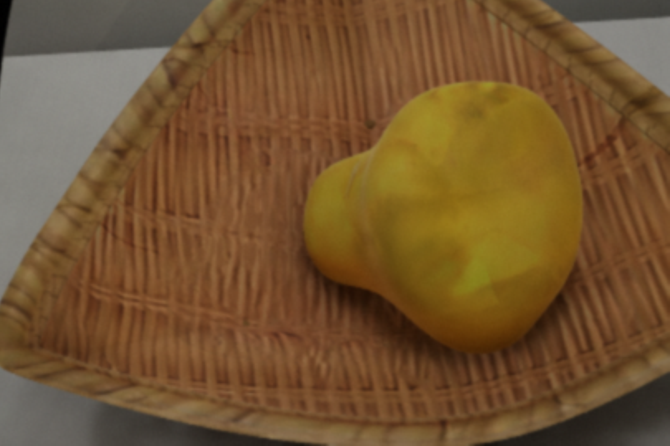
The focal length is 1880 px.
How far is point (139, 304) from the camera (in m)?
0.540
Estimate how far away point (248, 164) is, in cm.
59.0
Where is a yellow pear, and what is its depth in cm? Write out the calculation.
Pixel: (500, 228)
Opposite edges: (396, 306), (523, 87)
Size in pixels = sqrt((523 - 396)^2 + (306 - 87)^2) = 253 px
Real size ≈ 7.0 cm
Depth = focal length * real size / size in pixels = 1880 * 7.0 / 253 = 52.0 cm
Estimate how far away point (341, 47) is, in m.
0.615
